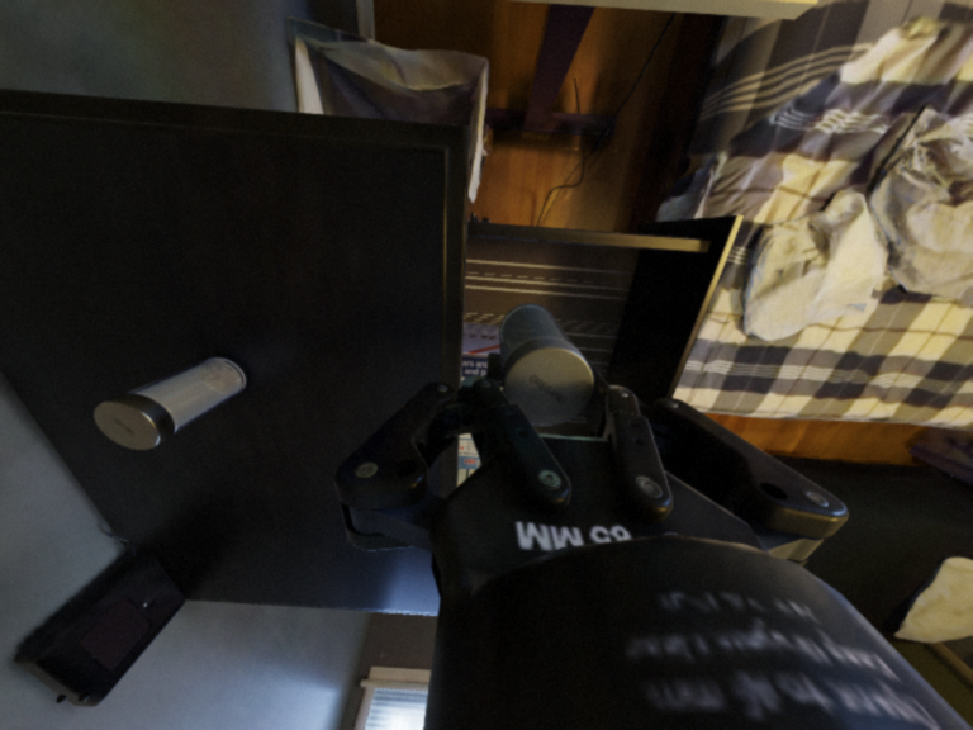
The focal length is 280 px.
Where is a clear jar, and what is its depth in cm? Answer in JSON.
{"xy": [531, 323], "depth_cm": 16.4}
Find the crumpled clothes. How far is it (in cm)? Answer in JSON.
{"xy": [839, 262], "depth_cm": 70.3}
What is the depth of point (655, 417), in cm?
11.9
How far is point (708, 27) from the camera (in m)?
0.73
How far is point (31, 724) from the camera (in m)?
0.35
